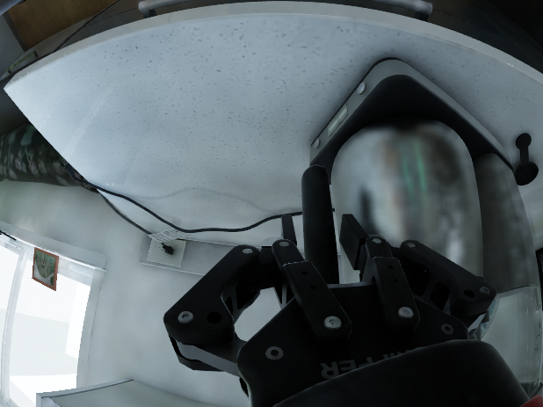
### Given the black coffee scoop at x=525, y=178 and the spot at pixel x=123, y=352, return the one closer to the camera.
the black coffee scoop at x=525, y=178

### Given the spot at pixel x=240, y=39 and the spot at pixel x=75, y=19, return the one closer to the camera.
the spot at pixel x=240, y=39

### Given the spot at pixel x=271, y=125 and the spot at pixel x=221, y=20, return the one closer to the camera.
the spot at pixel x=221, y=20

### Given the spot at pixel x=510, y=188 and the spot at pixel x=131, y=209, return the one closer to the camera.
the spot at pixel x=510, y=188

